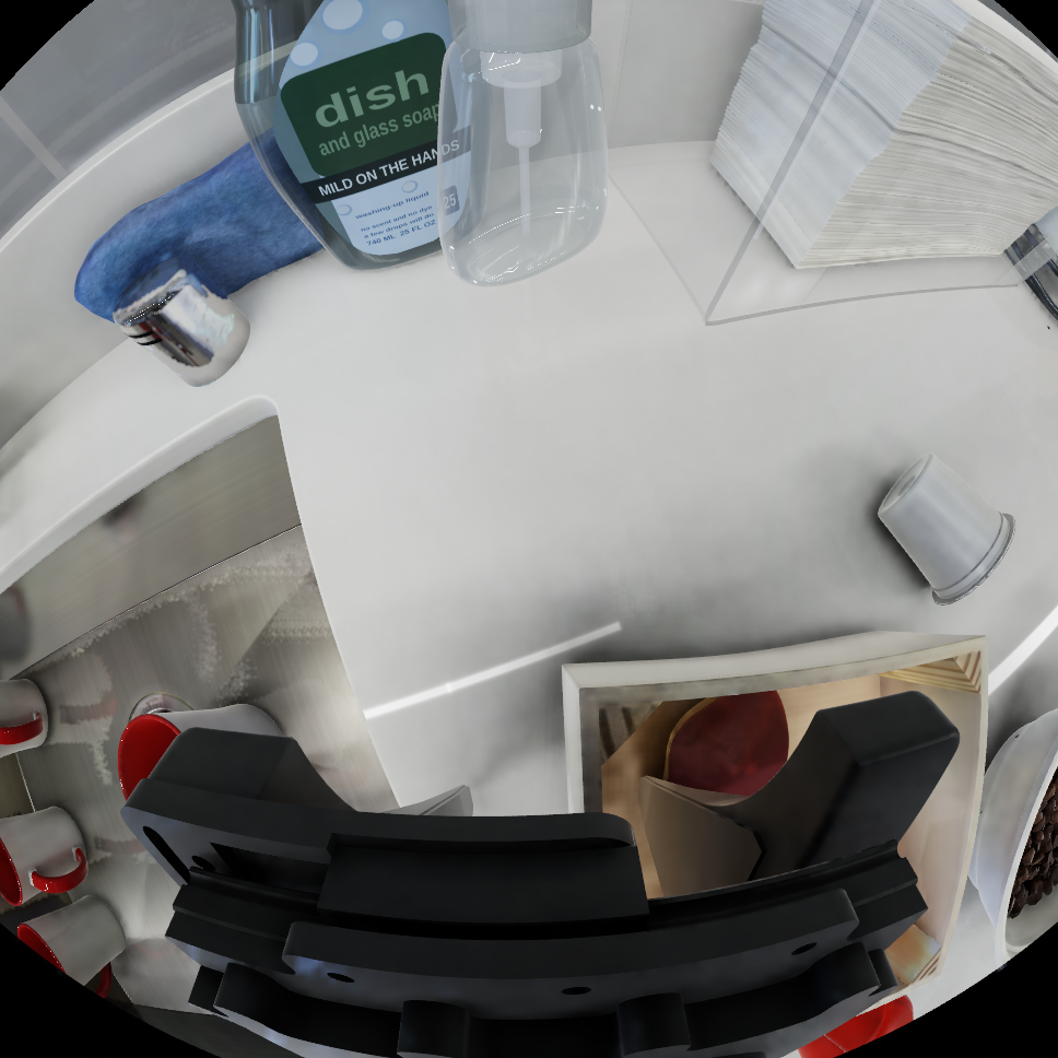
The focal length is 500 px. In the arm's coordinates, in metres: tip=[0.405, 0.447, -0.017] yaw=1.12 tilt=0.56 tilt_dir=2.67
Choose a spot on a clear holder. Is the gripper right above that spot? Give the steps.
Clear holder: pixel (826, 107)
Where the gripper would land: (554, 783)
Gap right in the picture ≈ 0.078 m
Gap up in the picture ≈ 0.179 m
Picture right, in the arm's axes = (cos(yaw), sin(yaw)) = (cos(1.12), sin(1.12)) = (0.436, 0.900)
Picture up, in the arm's axes = (-sin(yaw), cos(yaw)) = (-0.900, 0.436)
Move = gap right × picture right + gap up × picture up = 0.078 × (0.436, 0.900) + 0.179 × (-0.900, 0.436) = (-0.127, 0.148) m
Target = tip + move = (0.405, 0.447) + (-0.127, 0.148) = (0.278, 0.595) m
Length of the move = √((-0.127)² + 0.148²) = 0.195 m
Lined up (within 0.02 m)? 0.195 ≥ 0.02, so no
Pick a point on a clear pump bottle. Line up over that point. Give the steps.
Clear pump bottle: pixel (515, 154)
Where the gripper would land: (554, 783)
Gap right in the picture ≈ -0.003 m
Gap up in the picture ≈ 0.199 m
Picture right, in the arm's axes = (cos(yaw), sin(yaw)) = (cos(1.12), sin(1.12)) = (0.436, 0.900)
Picture up, in the arm's axes = (-sin(yaw), cos(yaw)) = (-0.900, 0.436)
Move = gap right × picture right + gap up × picture up = -0.003 × (0.436, 0.900) + 0.199 × (-0.900, 0.436) = (-0.180, 0.084) m
Target = tip + move = (0.405, 0.447) + (-0.180, 0.084) = (0.225, 0.531) m
Length of the move = √((-0.180)² + 0.084²) = 0.199 m
Already lined up (within 0.02 m)? 0.199 ≥ 0.02, so no
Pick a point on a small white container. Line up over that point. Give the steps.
Small white container: pixel (960, 531)
Where the gripper would land: (554, 783)
Gap right in the picture ≈ 0.154 m
Gap up in the picture ≈ 0.078 m
Picture right, in the arm's axes = (cos(yaw), sin(yaw)) = (cos(1.12), sin(1.12)) = (0.436, 0.900)
Picture up, in the arm's axes = (-sin(yaw), cos(yaw)) = (-0.900, 0.436)
Move = gap right × picture right + gap up × picture up = 0.154 × (0.436, 0.900) + 0.078 × (-0.900, 0.436) = (-0.003, 0.173) m
Target = tip + move = (0.405, 0.447) + (-0.003, 0.173) = (0.402, 0.620) m
Length of the move = √((-0.003)² + 0.173²) = 0.173 m
Already lined up (within 0.02 m)? 0.173 ≥ 0.02, so no
